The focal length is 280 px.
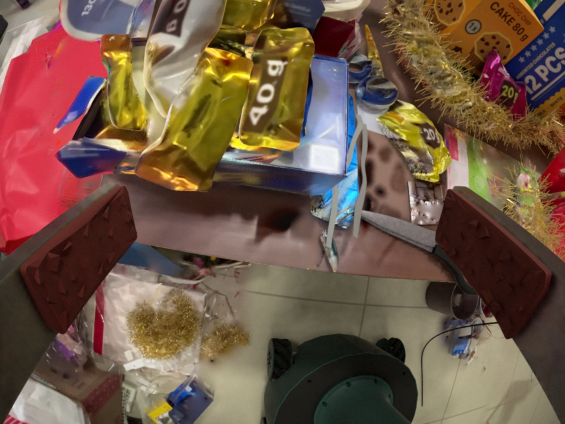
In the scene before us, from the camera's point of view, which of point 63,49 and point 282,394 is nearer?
point 63,49

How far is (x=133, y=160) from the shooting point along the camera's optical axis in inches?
6.62

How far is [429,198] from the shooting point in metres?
0.245

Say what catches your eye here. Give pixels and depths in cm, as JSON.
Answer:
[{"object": "gold tinsel decoration", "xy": [455, 84], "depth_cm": 19.4}, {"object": "yellow wrapped sweet", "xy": [420, 140], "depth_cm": 22.7}, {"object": "silver wrapped bar", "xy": [174, 39], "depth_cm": 11.2}, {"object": "blue rings", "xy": [369, 98], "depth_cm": 24.0}]

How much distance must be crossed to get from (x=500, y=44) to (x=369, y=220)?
0.753 feet

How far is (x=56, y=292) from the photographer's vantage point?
1.53 inches

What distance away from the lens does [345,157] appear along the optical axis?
0.168m

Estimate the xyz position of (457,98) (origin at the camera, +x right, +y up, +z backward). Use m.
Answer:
(0.160, 0.103, -0.201)

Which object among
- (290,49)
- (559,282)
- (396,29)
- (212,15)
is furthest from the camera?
(396,29)

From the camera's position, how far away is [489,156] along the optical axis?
0.270 metres

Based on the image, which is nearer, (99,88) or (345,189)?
(99,88)

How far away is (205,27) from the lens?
0.370 feet

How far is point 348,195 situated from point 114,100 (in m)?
0.190

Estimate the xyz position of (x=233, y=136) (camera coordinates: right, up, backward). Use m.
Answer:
(-0.031, 0.047, -0.166)

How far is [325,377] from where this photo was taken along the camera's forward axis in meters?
0.641

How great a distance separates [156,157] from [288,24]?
0.123m

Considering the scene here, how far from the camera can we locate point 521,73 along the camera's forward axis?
19.7 centimetres

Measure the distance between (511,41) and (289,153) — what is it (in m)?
0.260
